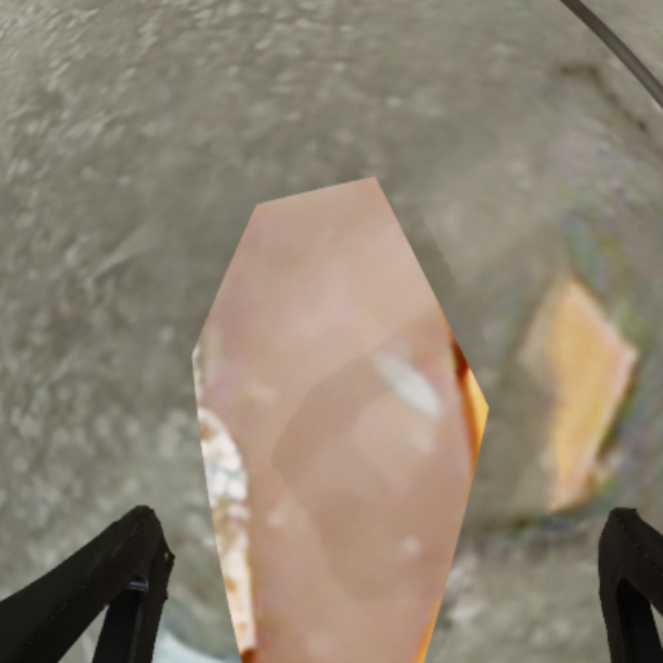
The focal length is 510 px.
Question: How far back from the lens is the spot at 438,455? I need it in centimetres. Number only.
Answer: 11.9

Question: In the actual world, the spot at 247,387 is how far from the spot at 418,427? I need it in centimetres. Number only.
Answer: 4.4

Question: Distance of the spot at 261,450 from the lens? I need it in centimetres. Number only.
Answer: 12.5

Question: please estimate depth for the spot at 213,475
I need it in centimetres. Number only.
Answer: 12.4

